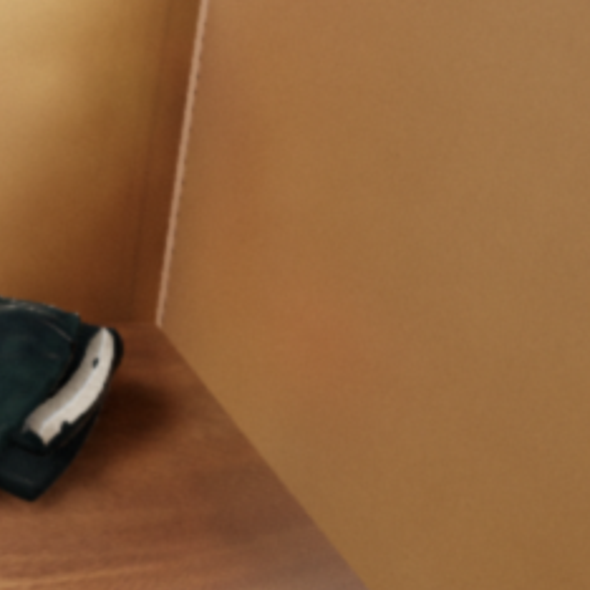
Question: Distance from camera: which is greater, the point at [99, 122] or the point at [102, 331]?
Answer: It's the point at [99, 122].

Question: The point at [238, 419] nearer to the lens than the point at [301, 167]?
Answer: No

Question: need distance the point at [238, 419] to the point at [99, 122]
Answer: Estimated: 474 millimetres.

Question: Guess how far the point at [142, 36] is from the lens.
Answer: About 731 millimetres from the camera.

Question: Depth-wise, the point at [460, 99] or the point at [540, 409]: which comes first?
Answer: It's the point at [540, 409].

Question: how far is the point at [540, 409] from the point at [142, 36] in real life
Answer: 716 millimetres or so.

